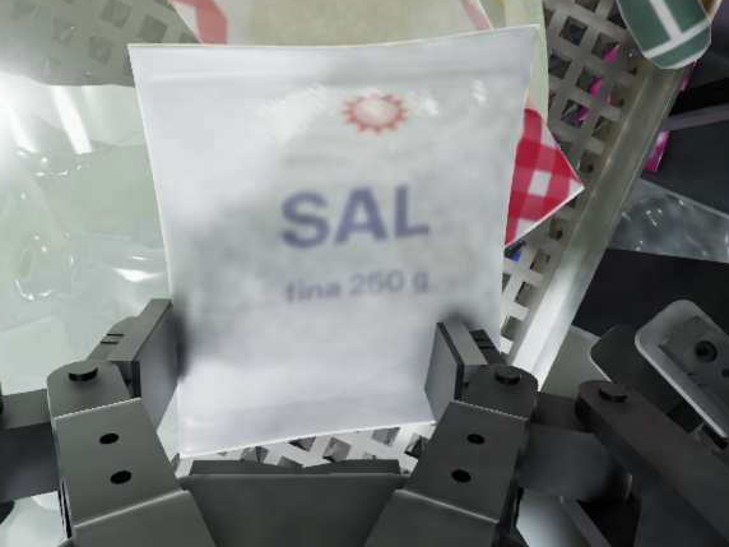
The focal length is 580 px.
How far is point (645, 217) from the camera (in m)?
1.288
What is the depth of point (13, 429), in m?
0.097
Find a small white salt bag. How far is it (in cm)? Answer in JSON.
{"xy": [354, 240], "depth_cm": 13.1}
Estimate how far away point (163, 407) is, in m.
0.133
